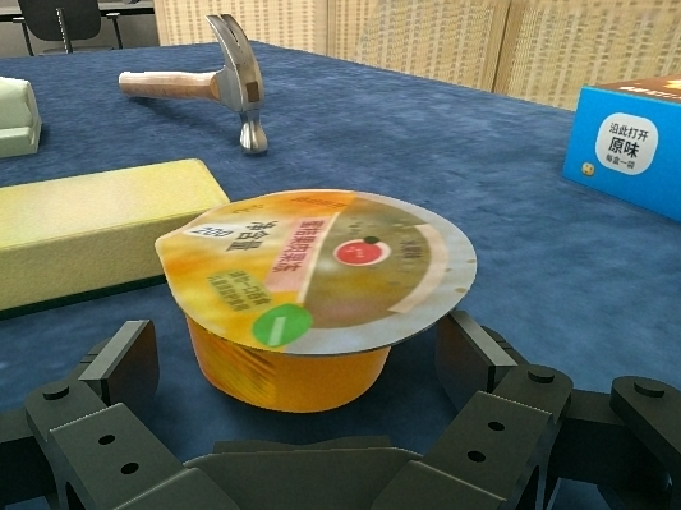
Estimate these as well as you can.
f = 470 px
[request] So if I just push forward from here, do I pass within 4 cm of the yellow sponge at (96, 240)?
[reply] No
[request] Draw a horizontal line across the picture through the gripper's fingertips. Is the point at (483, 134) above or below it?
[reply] Above
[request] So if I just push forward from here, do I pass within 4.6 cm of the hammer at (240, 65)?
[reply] No
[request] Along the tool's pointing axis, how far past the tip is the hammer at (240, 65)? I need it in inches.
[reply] 8 in
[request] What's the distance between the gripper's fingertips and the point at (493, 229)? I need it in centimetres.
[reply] 14 cm
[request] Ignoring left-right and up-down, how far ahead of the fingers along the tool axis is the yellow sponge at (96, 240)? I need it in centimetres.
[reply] 5 cm
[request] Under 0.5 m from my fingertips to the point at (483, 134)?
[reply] Yes
